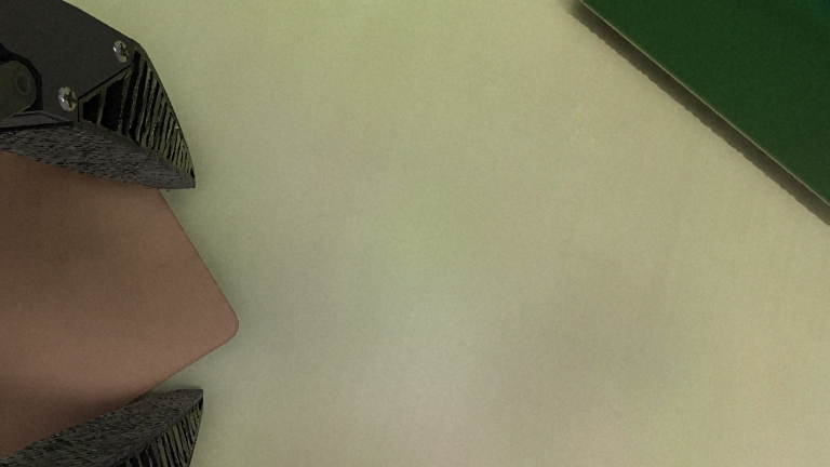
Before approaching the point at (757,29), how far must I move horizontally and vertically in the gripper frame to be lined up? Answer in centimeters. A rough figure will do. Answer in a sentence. To line the gripper up with the point at (757,29) in its own frame, it should move 18 cm to the right and 8 cm up.
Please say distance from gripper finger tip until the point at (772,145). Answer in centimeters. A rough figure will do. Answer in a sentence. Distance from the claw tips to the point at (772,145) is estimated at 22 cm.
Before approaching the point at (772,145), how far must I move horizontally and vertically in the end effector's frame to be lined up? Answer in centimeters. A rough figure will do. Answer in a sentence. The in-plane displacement from the gripper axis to the point at (772,145) amounts to 20 cm to the right and 5 cm up.
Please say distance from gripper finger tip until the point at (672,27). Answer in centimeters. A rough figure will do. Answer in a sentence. Distance from the claw tips to the point at (672,27) is estimated at 18 cm.
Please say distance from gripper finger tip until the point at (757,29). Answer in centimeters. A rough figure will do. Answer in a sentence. Distance from the claw tips to the point at (757,29) is estimated at 20 cm.
